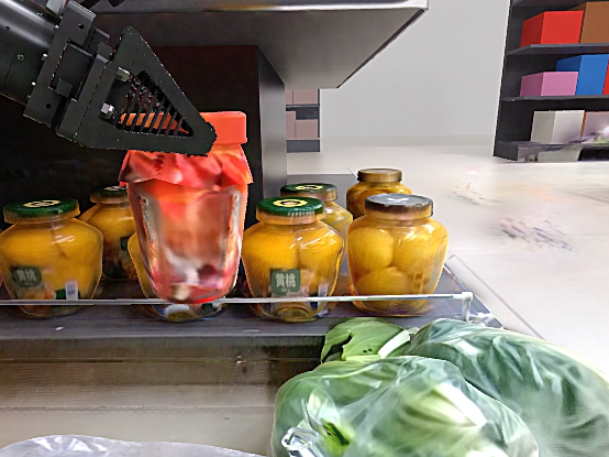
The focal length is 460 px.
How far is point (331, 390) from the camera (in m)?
0.383
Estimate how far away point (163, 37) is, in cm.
62.5
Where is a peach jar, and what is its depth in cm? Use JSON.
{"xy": [380, 247], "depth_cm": 53.6}
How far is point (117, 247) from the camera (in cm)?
67.7
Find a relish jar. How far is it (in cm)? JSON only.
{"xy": [202, 256], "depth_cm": 32.0}
